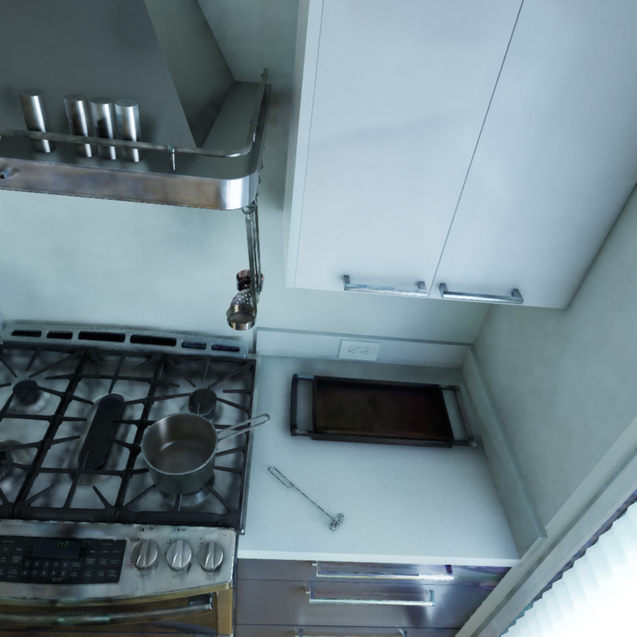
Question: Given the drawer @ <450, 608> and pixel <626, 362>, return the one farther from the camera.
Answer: The drawer @ <450, 608>

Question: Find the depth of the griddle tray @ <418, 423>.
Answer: 5 ft

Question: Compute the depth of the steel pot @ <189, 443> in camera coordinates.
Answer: 4 ft

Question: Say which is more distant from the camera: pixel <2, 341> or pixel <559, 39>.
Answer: Pixel <2, 341>

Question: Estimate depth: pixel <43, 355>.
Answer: 5 ft

